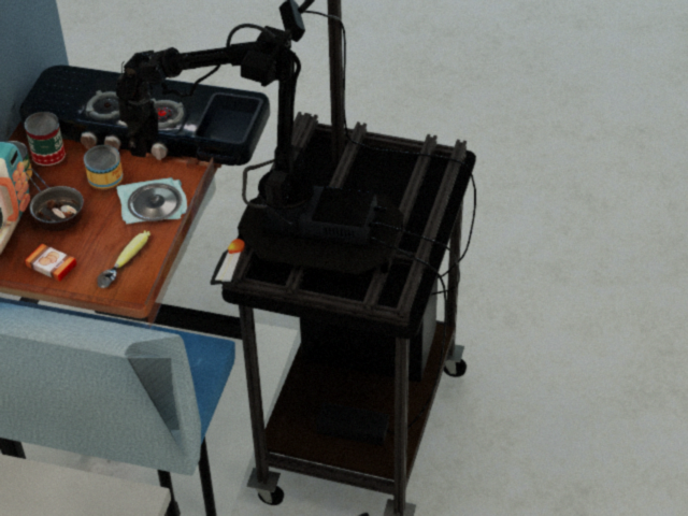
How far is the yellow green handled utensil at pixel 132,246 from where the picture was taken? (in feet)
Approx. 8.0 feet.
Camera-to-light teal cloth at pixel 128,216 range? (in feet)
Approx. 8.3 feet.
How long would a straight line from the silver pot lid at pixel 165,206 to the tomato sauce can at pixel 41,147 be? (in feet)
Approx. 0.9 feet.
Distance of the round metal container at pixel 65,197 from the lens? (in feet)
Approx. 8.4 feet.
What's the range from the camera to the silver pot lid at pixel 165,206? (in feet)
Approx. 8.3 feet.
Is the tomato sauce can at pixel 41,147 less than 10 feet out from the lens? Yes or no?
Yes.
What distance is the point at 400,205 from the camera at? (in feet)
Approx. 8.3 feet.
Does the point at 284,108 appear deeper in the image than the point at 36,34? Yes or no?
No.
